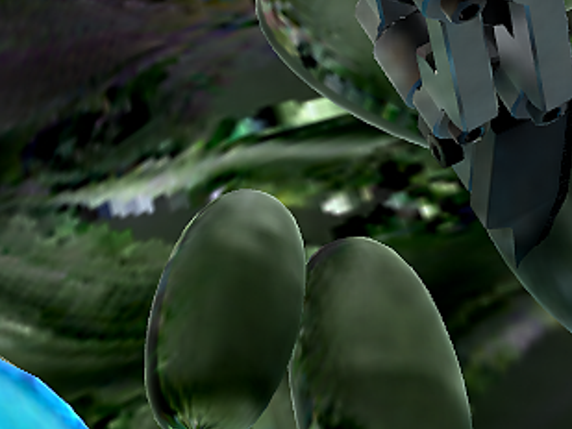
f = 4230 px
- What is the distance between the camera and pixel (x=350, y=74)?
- It's 68.5 centimetres away.
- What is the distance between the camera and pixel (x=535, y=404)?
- Maybe 72.0 centimetres.
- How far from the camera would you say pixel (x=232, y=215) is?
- I'd say 67.2 centimetres.
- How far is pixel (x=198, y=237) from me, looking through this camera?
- I'd estimate 67.0 centimetres.
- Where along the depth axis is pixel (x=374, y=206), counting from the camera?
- The depth is 73.9 centimetres.
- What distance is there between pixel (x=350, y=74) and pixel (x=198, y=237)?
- About 3.9 centimetres.
